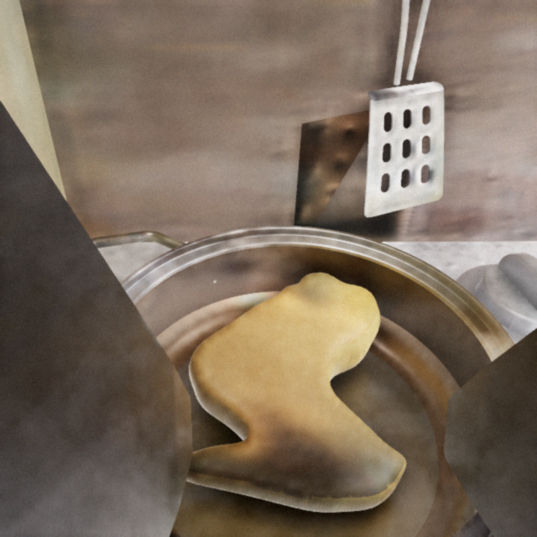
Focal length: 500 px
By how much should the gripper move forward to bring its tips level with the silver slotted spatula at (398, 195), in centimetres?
10.2 centimetres

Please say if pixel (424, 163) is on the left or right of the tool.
right

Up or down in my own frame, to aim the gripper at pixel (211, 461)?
down

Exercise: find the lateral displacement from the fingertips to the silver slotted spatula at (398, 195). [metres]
0.039 metres to the right

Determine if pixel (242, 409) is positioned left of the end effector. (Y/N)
Y

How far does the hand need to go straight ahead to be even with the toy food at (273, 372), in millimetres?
28 millimetres

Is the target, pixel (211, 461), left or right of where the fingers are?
left

